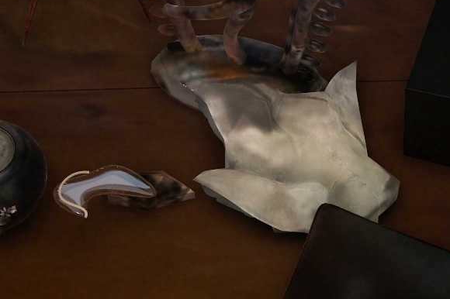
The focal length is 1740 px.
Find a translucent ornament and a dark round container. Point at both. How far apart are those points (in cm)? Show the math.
Translucent ornament: pixel (150, 192), depth ≈ 98.8 cm
Dark round container: pixel (32, 170), depth ≈ 97.0 cm
Gap in the image plane ≈ 6.5 cm
Depth gap = 98.8 - 97.0 = 1.8 cm
Distance = √(gap in the image plane² + depth gap²) = √(6.5² + 1.8²) = 6.7 cm
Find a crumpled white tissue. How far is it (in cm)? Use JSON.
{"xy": [309, 135], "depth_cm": 99.3}
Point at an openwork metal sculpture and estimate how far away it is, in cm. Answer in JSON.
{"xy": [269, 68], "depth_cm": 103.1}
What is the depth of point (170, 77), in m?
1.052
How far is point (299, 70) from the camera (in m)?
1.024
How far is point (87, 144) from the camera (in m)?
1.037
